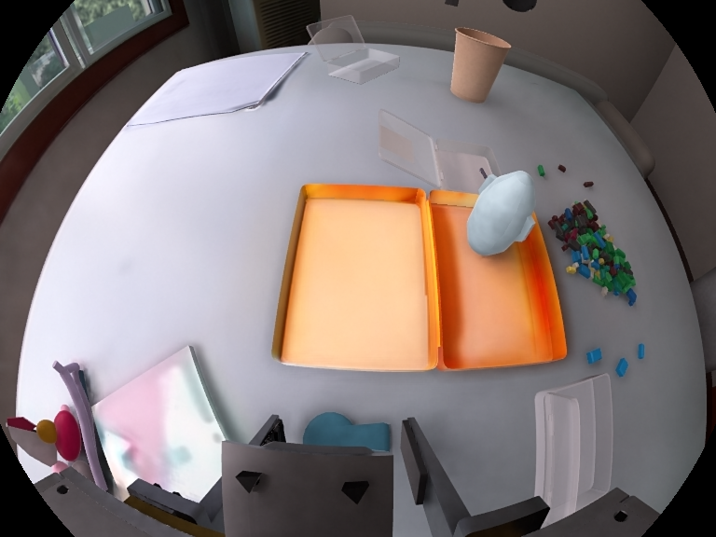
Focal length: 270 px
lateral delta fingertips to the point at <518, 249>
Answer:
right: 5 inches
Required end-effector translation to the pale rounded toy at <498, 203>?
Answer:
right: 3 inches; up: 5 inches; forward: 0 inches
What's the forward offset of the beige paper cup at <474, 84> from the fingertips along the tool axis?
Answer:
5 inches
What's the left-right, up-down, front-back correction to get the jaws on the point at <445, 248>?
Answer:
right: 3 inches; up: 4 inches; forward: 2 inches
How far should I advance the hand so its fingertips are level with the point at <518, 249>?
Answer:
2 inches
